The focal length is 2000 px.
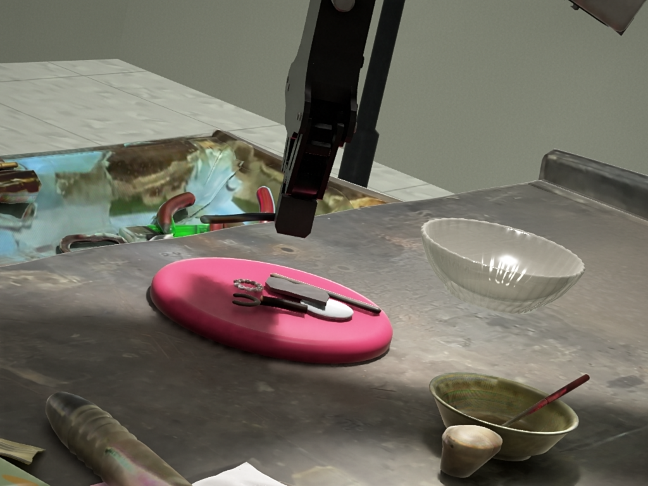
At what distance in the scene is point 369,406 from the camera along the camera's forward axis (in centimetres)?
92.2

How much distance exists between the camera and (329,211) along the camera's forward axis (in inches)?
55.82

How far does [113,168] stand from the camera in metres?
1.383

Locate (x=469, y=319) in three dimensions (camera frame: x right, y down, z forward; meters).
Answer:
(0.079, 0.042, 1.082)

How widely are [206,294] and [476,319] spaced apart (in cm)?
16.8

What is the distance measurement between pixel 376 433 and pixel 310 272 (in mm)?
222

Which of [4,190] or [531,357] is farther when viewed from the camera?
[4,190]

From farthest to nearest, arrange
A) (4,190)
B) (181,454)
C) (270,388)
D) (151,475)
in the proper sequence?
(4,190) > (270,388) > (181,454) > (151,475)

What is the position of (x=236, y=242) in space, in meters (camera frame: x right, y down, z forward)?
(-0.049, 0.000, 1.123)

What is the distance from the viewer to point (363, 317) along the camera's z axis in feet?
3.329

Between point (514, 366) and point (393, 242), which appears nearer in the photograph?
point (514, 366)

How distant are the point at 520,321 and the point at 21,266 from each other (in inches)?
10.98

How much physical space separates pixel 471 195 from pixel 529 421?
0.434 m

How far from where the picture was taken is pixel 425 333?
1.043 metres

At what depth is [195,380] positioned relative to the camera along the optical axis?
904mm

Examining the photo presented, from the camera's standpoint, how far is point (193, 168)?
4.744ft

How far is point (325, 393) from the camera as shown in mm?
925

